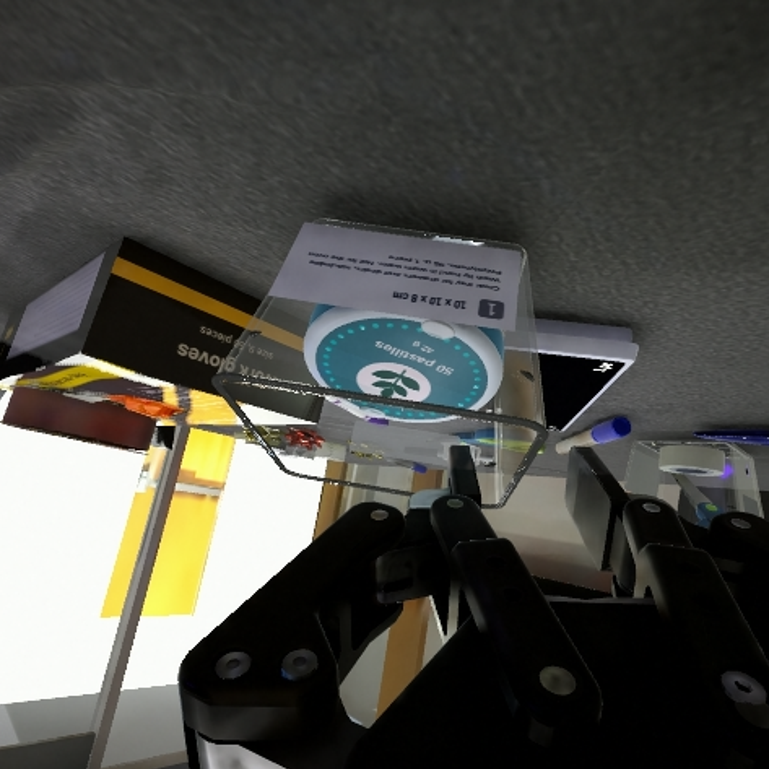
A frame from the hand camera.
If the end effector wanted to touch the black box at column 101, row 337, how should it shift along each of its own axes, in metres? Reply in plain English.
About 0.175 m left, 0.034 m up and 0.064 m forward.
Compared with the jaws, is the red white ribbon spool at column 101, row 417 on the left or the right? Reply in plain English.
Looks like left.
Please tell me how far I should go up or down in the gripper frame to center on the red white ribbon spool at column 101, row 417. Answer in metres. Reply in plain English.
In the tool frame, the vertical correction needed to align with the red white ribbon spool at column 101, row 417 is 0.042 m down.
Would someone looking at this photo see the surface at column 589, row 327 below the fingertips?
No.
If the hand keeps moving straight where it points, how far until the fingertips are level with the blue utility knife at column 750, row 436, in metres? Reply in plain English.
Around 0.195 m forward.
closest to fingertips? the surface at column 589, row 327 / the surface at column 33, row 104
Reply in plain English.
It would be the surface at column 589, row 327.
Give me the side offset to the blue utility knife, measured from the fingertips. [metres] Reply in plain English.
Around 0.206 m right.
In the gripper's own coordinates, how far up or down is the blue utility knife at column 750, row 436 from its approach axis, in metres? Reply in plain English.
In the gripper's frame, the vertical correction needed to align with the blue utility knife at column 750, row 436 is 0.064 m down.
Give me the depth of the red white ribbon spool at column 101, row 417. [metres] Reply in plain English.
That's 0.347 m.
